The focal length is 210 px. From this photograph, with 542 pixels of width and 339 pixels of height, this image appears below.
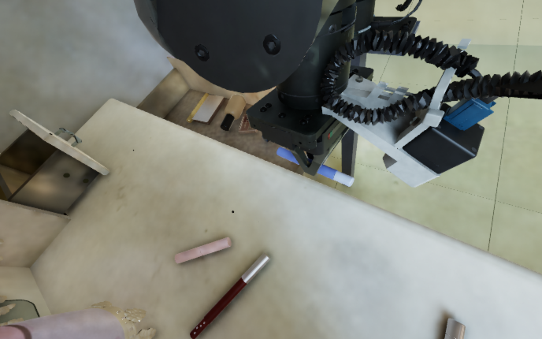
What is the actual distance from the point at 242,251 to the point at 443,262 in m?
0.233

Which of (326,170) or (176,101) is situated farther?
(176,101)

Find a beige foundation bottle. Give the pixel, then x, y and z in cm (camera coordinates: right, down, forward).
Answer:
[233, 104], at (-10.3, -18.0, 57.6)

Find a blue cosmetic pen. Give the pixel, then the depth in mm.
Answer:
(328, 173), 225 mm

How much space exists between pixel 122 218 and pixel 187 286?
0.195m

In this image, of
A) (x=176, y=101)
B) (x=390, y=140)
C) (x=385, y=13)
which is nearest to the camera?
(x=390, y=140)

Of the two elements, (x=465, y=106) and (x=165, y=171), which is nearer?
(x=465, y=106)

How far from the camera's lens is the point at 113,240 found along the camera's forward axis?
360 mm

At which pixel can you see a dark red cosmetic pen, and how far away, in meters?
(205,322), 0.245 meters

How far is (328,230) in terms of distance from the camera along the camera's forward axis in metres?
0.262

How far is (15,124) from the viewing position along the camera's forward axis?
1.650ft

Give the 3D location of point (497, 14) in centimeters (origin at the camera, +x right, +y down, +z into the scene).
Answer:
(138.8, -94.6, 126.1)

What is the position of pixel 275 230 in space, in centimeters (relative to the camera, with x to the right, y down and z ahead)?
(0.6, 8.5, 28.3)

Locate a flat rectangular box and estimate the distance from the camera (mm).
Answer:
[209,109], 642 mm

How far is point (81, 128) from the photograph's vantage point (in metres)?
0.580

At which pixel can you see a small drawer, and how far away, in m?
(40,183), 0.381 m

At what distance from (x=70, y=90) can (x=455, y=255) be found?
0.873 m

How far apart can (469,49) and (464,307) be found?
163.1cm

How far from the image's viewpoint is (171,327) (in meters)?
0.264

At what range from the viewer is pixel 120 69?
0.647 meters

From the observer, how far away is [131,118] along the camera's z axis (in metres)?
0.527

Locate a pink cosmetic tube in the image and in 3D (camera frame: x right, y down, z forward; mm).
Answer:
(199,251), at (-99, 114, 287)

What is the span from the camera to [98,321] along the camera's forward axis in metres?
0.217
